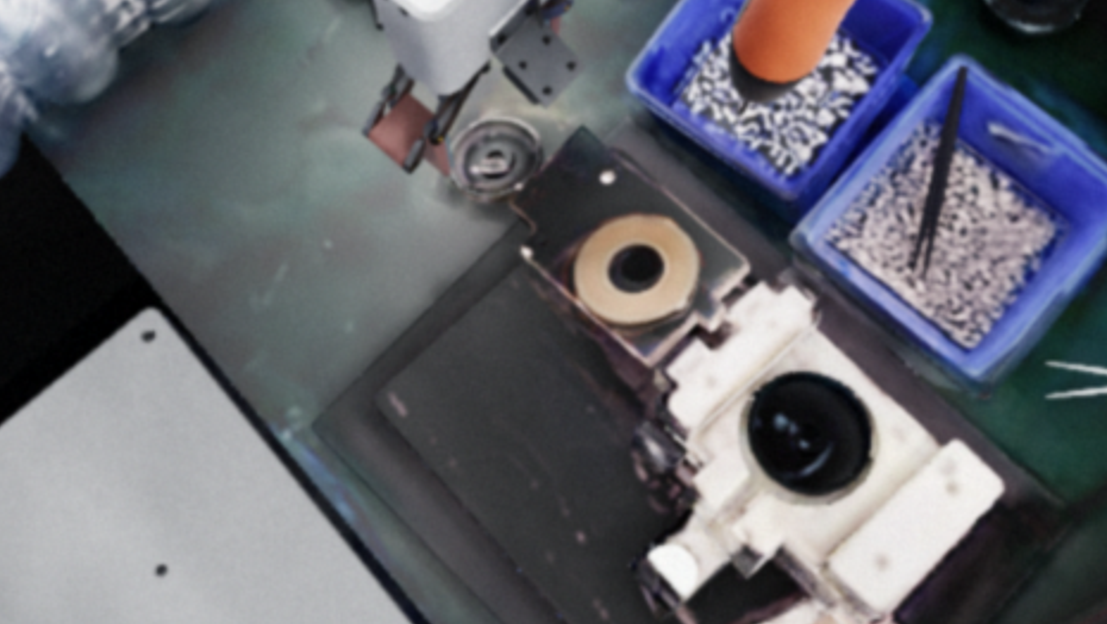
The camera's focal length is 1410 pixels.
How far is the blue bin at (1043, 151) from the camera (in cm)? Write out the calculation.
True size ≈ 15.0 cm
Edges: (873, 336), (1054, 119)
Size in pixels = sqrt((1054 - 873)^2 + (336 - 119)^2) = 283 px
Depth = focal length * true size / size in pixels = 1410 * 15.0 / 283 = 74.7 cm
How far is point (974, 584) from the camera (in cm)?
74.9
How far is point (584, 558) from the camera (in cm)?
75.4
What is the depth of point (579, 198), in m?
0.77
